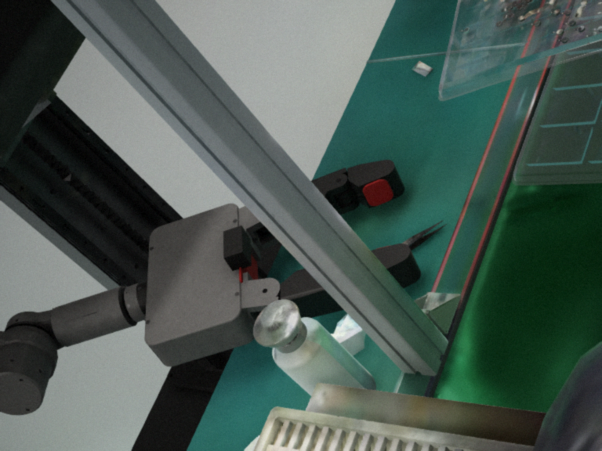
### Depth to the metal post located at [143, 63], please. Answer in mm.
roughly 736 millimetres

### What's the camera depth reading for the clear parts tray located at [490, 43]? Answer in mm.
roughly 1266 millimetres

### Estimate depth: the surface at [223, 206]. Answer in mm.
roughly 1227 millimetres

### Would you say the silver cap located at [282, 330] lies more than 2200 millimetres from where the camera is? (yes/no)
no

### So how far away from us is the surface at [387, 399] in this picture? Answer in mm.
roughly 912 millimetres

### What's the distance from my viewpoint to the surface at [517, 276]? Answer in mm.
roughly 1048 millimetres

